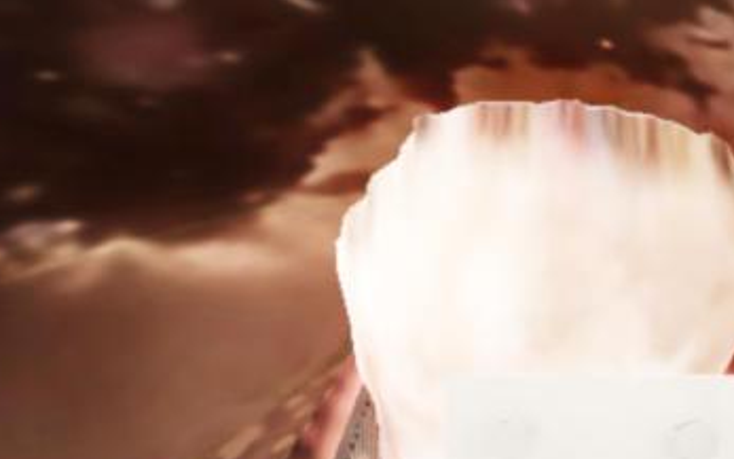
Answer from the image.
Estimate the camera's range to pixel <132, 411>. 30.4 cm
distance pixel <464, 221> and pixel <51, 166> 14.8 cm
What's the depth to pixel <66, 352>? 28.9 cm
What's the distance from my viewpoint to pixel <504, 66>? 23.3 cm
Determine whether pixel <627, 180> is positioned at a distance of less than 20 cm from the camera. yes
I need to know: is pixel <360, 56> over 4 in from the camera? yes
